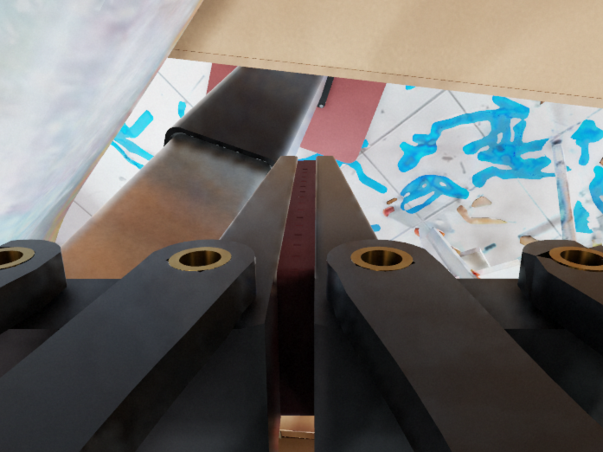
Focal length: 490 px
**Question:** Work out how far pixel (510, 30) is from the camera's viewpoint. (in cm) Roughly is fine. Use a full sentence.
**Answer:** The distance from the camera to pixel (510, 30) is 15 cm.

**Question:** Taking 100 cm as the threshold, is pixel (86, 228) beyond it from the camera?
**Answer:** no

**Question:** Measure pixel (510, 30) to pixel (477, 159), straight line. (in cm) Roughly is fine. Use a full sentence.
**Answer:** distance from pixel (510, 30) to pixel (477, 159) is roughly 134 cm

